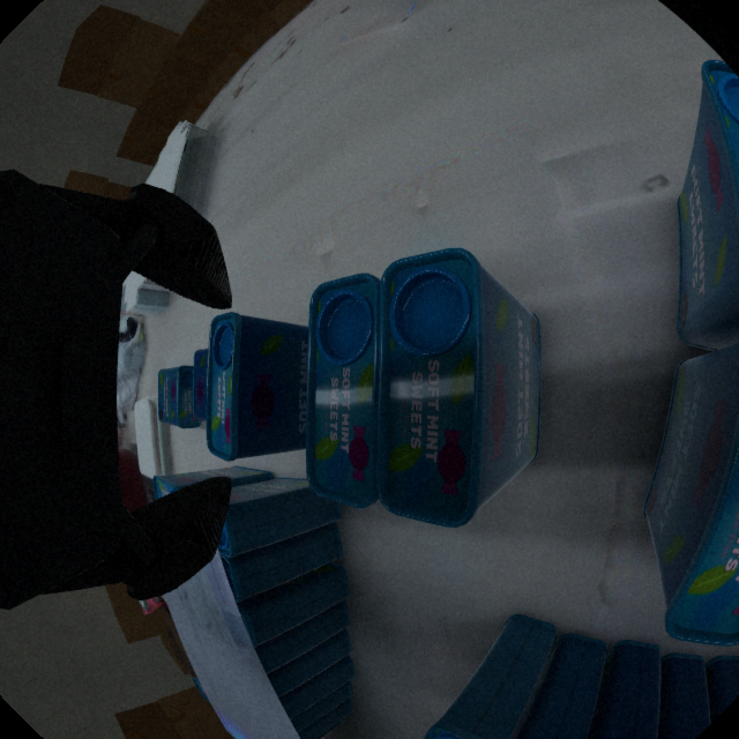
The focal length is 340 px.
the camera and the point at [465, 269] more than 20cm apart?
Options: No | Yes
No
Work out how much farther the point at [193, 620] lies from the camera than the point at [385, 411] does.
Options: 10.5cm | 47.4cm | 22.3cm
10.5cm
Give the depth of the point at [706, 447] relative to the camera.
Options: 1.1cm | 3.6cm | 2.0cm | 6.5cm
6.5cm
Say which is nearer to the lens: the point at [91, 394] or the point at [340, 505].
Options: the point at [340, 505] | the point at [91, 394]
the point at [91, 394]
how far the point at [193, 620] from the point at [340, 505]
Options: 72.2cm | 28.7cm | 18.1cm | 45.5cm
18.1cm
